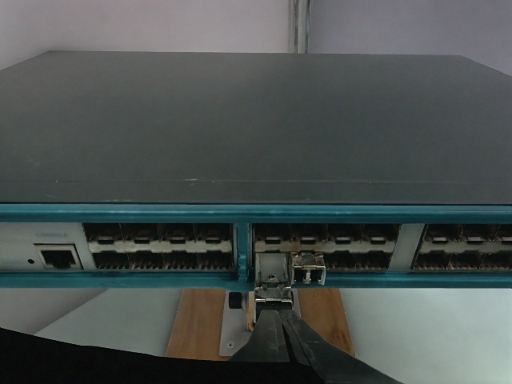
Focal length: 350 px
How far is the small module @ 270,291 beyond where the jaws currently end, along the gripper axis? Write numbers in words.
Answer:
nine millimetres
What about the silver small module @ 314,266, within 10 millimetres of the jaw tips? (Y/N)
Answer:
N
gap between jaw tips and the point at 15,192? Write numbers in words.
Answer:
one hundred ten millimetres
